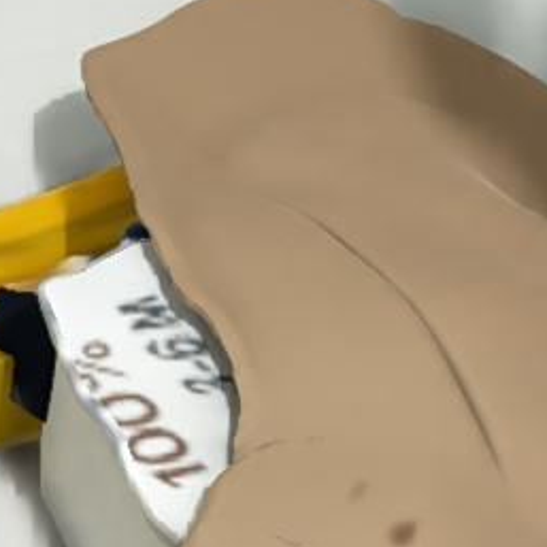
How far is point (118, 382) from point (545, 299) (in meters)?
0.104

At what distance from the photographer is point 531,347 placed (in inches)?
25.93

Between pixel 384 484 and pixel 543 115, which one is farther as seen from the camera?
pixel 543 115

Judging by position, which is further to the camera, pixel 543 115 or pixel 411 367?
pixel 543 115

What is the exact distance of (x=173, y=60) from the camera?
76.8cm

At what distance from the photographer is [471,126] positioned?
0.784m

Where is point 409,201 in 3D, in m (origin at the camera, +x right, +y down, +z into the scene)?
(0.033, -0.017, 0.711)

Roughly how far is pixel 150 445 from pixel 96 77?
0.144 metres

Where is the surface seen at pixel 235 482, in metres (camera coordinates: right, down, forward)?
(-0.008, 0.043, 0.613)

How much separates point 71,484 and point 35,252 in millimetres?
83

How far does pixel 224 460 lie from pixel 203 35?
7.29 inches

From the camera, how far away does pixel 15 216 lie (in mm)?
776

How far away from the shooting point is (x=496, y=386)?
0.644m

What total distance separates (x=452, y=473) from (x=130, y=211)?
0.577ft

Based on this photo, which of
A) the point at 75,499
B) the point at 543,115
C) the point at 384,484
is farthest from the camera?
the point at 543,115

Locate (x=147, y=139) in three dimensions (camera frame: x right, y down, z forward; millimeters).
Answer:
(-31, -33, 721)

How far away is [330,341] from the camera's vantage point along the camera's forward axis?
64.4 centimetres

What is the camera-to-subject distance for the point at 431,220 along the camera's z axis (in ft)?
2.315

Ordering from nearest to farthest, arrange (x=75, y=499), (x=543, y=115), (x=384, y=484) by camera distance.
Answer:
(x=384, y=484)
(x=75, y=499)
(x=543, y=115)

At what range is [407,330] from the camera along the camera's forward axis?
650 mm

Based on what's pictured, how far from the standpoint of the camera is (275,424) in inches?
24.66

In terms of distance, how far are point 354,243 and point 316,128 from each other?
0.072 metres
